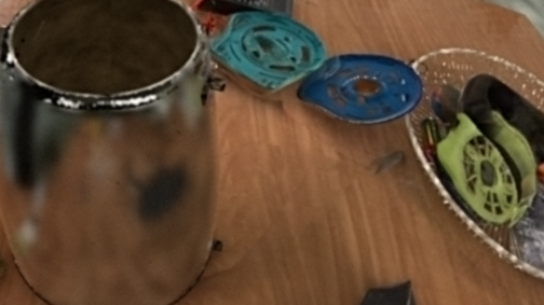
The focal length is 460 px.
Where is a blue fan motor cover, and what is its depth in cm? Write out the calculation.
Position in the image: (375, 89)
Endpoints: (297, 89), (422, 89)
Apparent size = 422 - 297 = 125 px
True size ~ 13.3 cm
Distance from the camera = focal length * true size / apparent size = 460 * 13.3 / 125 = 48.9 cm
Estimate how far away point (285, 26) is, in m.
0.522
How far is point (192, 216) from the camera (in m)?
0.248
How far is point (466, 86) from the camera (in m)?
0.510
